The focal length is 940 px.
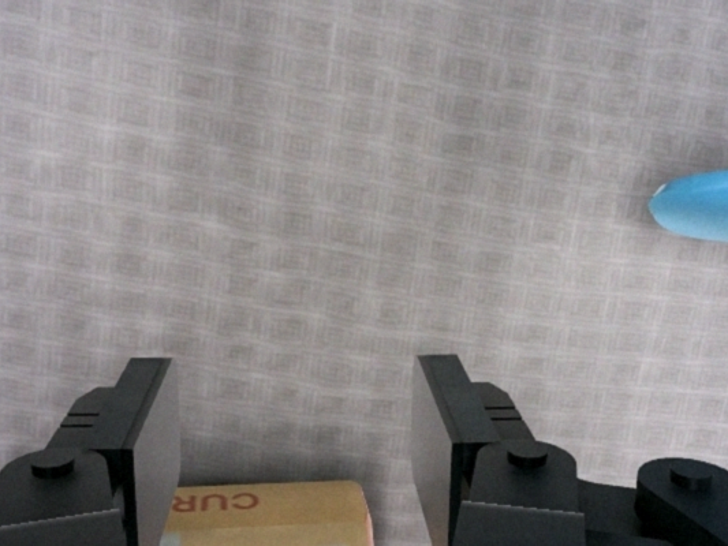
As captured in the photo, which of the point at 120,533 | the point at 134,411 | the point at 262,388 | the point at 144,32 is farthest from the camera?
the point at 262,388

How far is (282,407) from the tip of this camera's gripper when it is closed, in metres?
0.059

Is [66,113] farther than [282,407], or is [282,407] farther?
[282,407]

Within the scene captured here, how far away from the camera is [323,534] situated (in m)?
0.199

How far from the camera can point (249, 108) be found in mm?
193

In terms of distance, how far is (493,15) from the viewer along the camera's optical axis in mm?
196

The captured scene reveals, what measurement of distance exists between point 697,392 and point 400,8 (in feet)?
0.379

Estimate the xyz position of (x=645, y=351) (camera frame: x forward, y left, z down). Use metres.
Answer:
(0.221, -0.066, 0.019)

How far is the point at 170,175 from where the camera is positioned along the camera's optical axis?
0.636ft

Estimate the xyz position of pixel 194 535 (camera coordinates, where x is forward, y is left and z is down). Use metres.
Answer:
(0.195, 0.035, 0.054)

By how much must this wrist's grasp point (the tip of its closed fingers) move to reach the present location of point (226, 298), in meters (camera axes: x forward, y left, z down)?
(0.049, 0.019, -0.019)

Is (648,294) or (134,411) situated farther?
(648,294)

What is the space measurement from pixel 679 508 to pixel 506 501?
19mm

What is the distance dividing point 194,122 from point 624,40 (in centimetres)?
9.3

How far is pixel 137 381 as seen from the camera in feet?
0.461

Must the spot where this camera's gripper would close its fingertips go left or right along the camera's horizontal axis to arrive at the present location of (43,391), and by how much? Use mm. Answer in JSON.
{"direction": "left", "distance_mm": 57}

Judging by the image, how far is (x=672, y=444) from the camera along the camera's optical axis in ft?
0.751

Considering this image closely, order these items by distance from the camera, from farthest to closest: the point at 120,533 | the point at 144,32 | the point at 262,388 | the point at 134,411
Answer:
the point at 262,388, the point at 144,32, the point at 134,411, the point at 120,533

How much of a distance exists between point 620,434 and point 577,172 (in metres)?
0.066

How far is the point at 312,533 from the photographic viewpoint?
0.653ft

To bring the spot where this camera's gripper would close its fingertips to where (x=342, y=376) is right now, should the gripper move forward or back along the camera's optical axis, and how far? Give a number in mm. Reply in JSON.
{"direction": "forward", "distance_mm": 58}

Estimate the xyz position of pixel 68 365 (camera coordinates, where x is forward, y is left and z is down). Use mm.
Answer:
(201, 63, 20)

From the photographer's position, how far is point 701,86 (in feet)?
0.678

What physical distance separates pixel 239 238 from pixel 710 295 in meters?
0.110

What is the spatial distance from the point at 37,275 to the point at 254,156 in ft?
0.167

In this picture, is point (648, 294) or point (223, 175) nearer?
point (223, 175)

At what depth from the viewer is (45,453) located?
0.365ft
